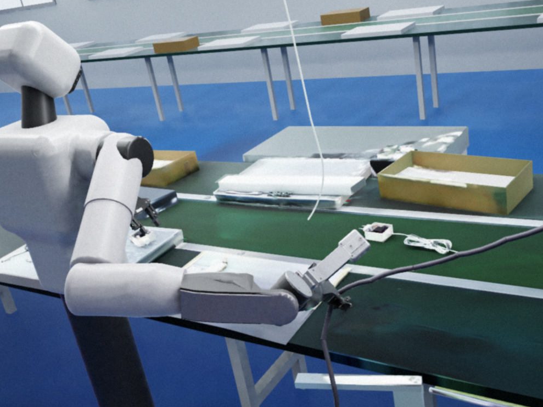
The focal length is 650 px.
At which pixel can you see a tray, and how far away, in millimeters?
[294,197], 2068 millimeters

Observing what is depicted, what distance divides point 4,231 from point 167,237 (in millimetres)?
773

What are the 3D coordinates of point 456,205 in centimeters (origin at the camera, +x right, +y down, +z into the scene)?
(53.2, 0.6, 186.5)

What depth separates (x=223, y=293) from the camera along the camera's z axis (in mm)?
1015

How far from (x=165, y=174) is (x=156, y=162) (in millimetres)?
145

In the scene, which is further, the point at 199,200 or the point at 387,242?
the point at 199,200

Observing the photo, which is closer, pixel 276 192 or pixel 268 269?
pixel 268 269

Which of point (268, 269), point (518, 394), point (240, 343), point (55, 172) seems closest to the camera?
point (518, 394)

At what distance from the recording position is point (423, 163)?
2105 mm

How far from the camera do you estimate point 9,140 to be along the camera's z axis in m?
1.292

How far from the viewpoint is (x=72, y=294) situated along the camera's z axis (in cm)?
103.9

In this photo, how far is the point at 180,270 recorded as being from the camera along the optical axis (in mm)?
1066

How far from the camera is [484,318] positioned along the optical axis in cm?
136.2

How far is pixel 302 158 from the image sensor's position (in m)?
2.486

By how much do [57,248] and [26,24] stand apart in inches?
18.07

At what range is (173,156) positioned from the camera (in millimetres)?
2638

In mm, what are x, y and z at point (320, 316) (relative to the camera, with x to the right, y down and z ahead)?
(111, 258, 1477)

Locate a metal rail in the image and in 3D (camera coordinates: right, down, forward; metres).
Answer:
(500, 288), at (0.512, 0.190, 1.451)

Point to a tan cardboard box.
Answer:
(428,170)

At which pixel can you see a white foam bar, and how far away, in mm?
[282, 185], 2115 mm

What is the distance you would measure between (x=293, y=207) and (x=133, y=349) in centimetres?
74.7
